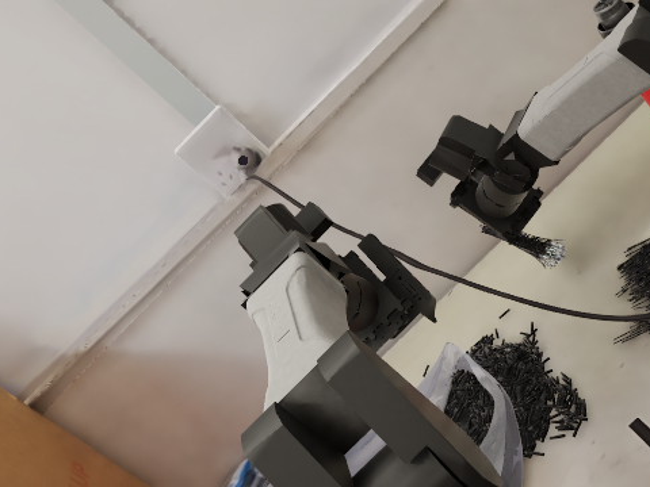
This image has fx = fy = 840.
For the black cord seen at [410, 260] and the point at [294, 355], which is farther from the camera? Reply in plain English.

The black cord seen at [410, 260].

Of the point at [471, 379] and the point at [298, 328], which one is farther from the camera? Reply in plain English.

It's the point at [471, 379].

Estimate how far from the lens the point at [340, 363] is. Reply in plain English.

Maybe 0.466 m.

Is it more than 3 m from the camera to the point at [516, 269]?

No

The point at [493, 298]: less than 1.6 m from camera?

Yes

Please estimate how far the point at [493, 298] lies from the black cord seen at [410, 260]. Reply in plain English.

About 0.235 m.

